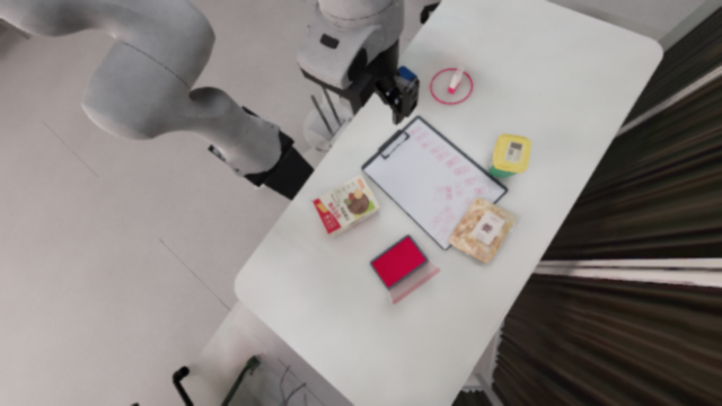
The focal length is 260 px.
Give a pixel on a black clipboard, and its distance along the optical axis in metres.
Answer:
[401, 131], 0.714 metres

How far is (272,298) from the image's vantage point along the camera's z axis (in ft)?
2.211

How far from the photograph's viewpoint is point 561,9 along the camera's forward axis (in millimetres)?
738

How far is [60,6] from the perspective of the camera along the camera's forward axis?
0.326 metres

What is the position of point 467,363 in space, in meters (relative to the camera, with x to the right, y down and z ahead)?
(0.238, 0.359, 0.577)

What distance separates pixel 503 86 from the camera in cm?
71.1

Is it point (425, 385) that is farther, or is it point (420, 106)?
point (420, 106)

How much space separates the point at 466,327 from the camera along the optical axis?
0.593 m

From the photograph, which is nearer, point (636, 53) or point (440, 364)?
point (440, 364)

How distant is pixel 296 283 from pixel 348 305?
14.7 centimetres

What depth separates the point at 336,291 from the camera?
0.654 metres

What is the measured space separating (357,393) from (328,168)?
0.559 meters

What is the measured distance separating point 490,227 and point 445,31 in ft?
1.981

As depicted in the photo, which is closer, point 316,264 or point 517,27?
point 316,264

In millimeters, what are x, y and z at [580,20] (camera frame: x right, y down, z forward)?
(613, -509, 722)

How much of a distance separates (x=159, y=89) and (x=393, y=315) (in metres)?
0.635

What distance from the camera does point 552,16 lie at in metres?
0.737

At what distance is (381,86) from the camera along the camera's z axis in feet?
1.195
